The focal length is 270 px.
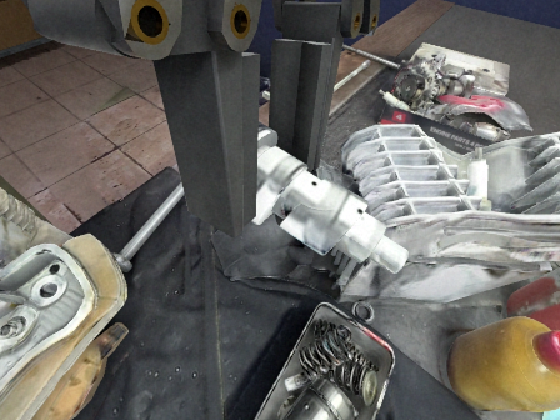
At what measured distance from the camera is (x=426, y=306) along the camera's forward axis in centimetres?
28.4

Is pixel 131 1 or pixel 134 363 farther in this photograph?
pixel 134 363

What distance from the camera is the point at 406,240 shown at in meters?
0.16

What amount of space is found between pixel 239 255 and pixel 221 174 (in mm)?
211

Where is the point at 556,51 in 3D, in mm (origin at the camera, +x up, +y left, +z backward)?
(388, -665, -645)

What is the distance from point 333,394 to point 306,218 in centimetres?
16.4

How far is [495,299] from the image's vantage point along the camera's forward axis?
0.29 meters

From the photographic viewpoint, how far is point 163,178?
1.117ft

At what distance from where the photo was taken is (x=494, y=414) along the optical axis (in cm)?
24.4

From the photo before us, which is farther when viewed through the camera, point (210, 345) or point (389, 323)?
point (389, 323)

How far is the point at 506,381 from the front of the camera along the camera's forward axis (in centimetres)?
19.6

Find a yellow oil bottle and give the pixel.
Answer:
[481, 376]

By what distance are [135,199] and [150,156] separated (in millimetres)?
1593

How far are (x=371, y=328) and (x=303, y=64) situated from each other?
9.64 inches

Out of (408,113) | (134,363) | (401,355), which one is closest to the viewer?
(134,363)

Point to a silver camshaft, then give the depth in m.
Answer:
[300, 205], 0.099 m

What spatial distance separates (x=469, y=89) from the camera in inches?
16.12

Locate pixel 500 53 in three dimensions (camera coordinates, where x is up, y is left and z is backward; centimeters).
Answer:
(37.5, -51.7, -62.3)

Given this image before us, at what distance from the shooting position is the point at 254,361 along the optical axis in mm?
245
